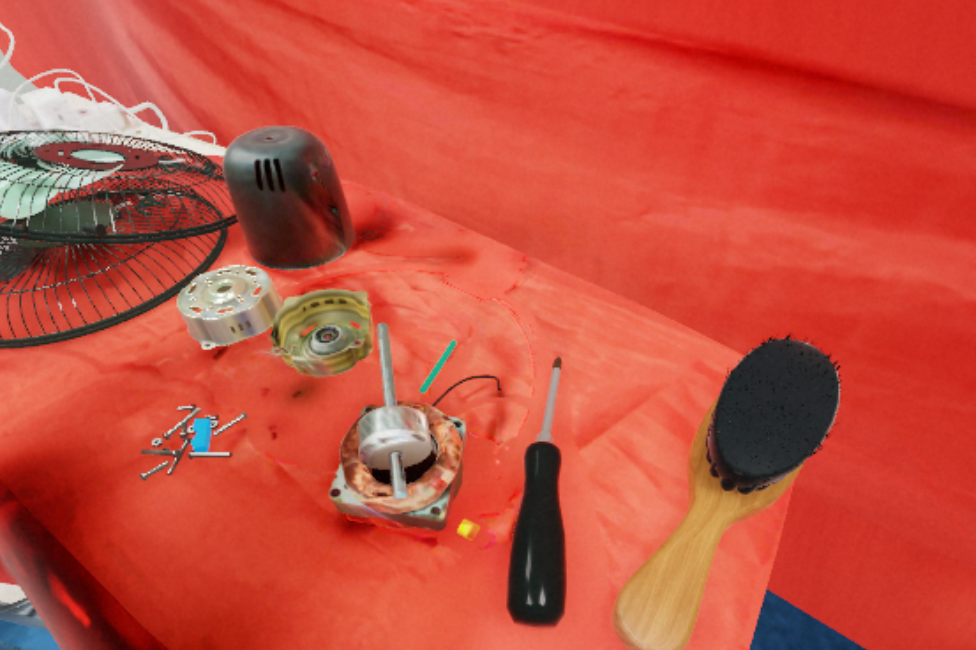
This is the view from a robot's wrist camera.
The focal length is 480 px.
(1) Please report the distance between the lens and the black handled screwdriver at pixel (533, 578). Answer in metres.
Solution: Approx. 0.251 m.
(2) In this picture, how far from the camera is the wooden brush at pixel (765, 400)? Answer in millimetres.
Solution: Approx. 308 mm.
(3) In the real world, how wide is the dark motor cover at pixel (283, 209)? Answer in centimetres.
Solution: Approx. 10.1 cm.
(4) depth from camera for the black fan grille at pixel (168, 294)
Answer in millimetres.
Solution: Approx. 452 mm.
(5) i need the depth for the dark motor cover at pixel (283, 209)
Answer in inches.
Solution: Approx. 17.4 in.
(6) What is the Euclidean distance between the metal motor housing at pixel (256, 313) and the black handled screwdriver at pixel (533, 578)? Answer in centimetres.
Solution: Approx. 31.5 cm.
